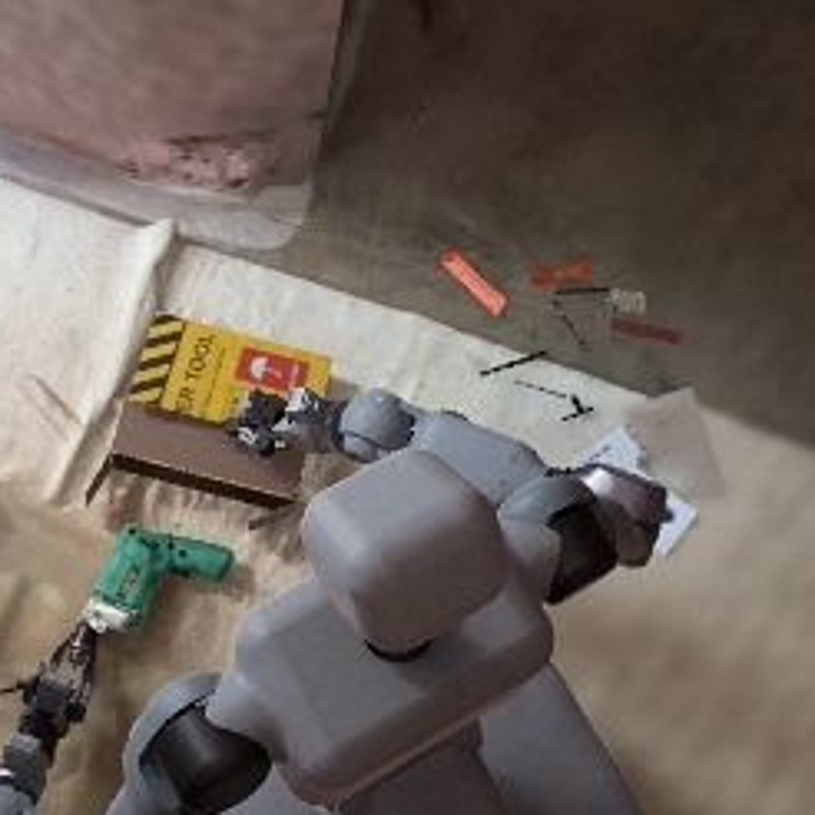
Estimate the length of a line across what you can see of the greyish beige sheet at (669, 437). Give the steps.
Physical size ~ 17.4 cm
Edge pixels: (656, 397), (690, 499)
Size in the image = sqrt((690 - 656)**2 + (499 - 397)**2) = 108 px
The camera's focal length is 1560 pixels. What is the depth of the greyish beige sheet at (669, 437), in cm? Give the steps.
Depth = focal length * physical size / size in the image = 1560 * 17.4 / 108 = 251.3 cm
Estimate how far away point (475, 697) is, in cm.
154.5
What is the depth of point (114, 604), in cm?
225.8
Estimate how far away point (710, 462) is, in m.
2.509
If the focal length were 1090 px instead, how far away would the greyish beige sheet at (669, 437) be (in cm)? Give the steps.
Depth = focal length * physical size / size in the image = 1090 * 17.4 / 108 = 175.6 cm
